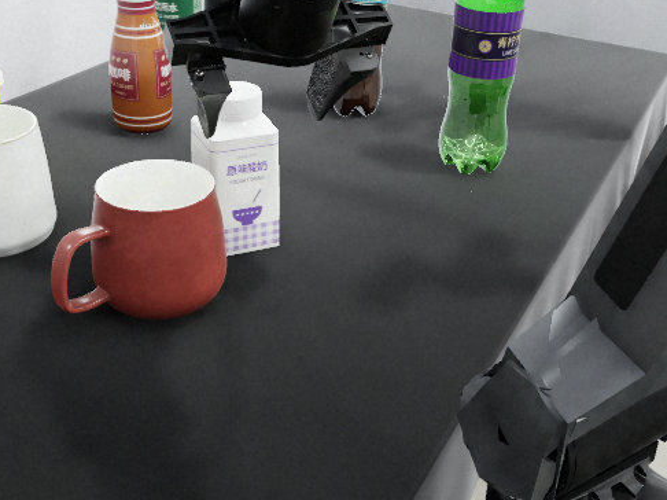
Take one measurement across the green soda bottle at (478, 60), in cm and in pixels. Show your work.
True size ~ 6.0 cm
Opposite edges: (448, 57), (515, 65)
Size in the image = sqrt((515 - 448)**2 + (65 - 57)**2) = 67 px
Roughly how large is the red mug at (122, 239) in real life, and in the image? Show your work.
True size ~ 10.6 cm
Opposite edges: (62, 239), (224, 239)
Size in the image = 224 - 62 = 162 px
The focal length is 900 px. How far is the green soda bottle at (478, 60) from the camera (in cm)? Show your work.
Depth = focal length * true size / size in the image = 900 * 6.0 / 67 = 80.6 cm
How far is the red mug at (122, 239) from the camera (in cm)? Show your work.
Depth = focal length * true size / size in the image = 900 * 10.6 / 162 = 58.9 cm
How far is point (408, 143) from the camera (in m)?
0.906
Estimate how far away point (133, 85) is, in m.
0.855
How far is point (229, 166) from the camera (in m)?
0.660
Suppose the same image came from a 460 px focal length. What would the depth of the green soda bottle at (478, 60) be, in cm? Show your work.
Depth = focal length * true size / size in the image = 460 * 6.0 / 67 = 41.2 cm
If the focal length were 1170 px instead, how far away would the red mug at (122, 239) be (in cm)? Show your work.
Depth = focal length * true size / size in the image = 1170 * 10.6 / 162 = 76.6 cm
